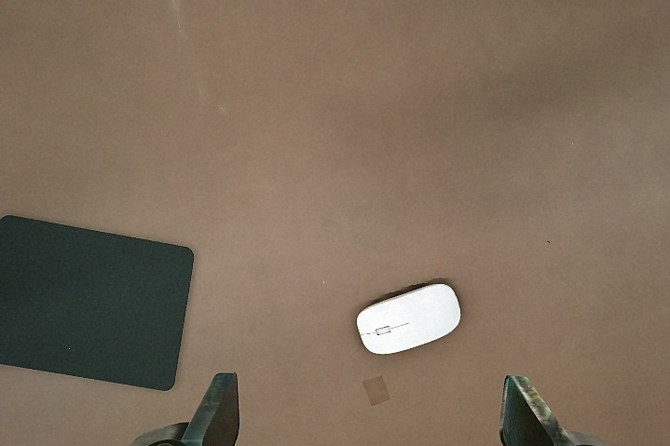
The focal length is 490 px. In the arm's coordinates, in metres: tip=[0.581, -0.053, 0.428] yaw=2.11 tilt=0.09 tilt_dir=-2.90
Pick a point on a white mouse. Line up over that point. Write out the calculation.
White mouse: at (393, 322)
Going straight down, the gripper lands at: (351, 239)
Error right in the image ~ 0.045 m
Error up in the image ~ -0.086 m
Image right, in the arm's axes = (cos(yaw), sin(yaw)) = (cos(2.11), sin(2.11)) = (-0.513, 0.858)
Image up, in the arm's axes = (-sin(yaw), cos(yaw)) = (-0.858, -0.513)
Move = error right * image right + error up * image up = 0.045 * (-0.513, 0.858) + (-0.086) * (-0.858, -0.513) = (0.051, 0.083) m
Goal = tip + move = (0.581, -0.053) + (0.051, 0.083) = (0.632, 0.030) m
Distance to move = sqrt(0.051**2 + 0.083**2) = 0.097 m
Lined up before the move (within 0.02 m)? 0.097 >= 0.02, so no
